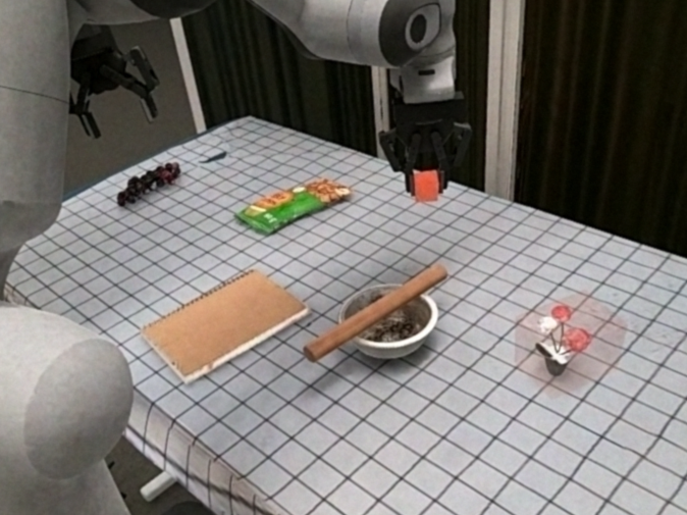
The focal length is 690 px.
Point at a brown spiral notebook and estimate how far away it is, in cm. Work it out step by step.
Location: (246, 304)
Endpoints: (162, 357), (282, 287)
Apparent size = √((282 - 162)² + (357 - 287)²) = 139 px
Physical size ≈ 21.5 cm
Distance = focal length × physical size / apparent size = 690 × 21.5 / 139 = 106.7 cm
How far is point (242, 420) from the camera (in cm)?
88.7
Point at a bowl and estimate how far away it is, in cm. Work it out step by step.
Location: (421, 310)
Endpoints: (367, 354), (437, 310)
Apparent size = √((437 - 367)² + (354 - 310)²) = 83 px
Physical size ≈ 11.5 cm
Distance = focal length × physical size / apparent size = 690 × 11.5 / 83 = 95.6 cm
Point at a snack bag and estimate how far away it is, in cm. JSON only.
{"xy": [277, 207], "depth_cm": 126.2}
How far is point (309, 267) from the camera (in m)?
1.15
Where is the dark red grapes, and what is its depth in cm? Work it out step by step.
Location: (165, 172)
Endpoints: (116, 198), (179, 168)
Apparent size = √((179 - 116)² + (198 - 168)²) = 70 px
Physical size ≈ 15.1 cm
Distance = focal length × physical size / apparent size = 690 × 15.1 / 70 = 148.8 cm
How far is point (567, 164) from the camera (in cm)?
152.1
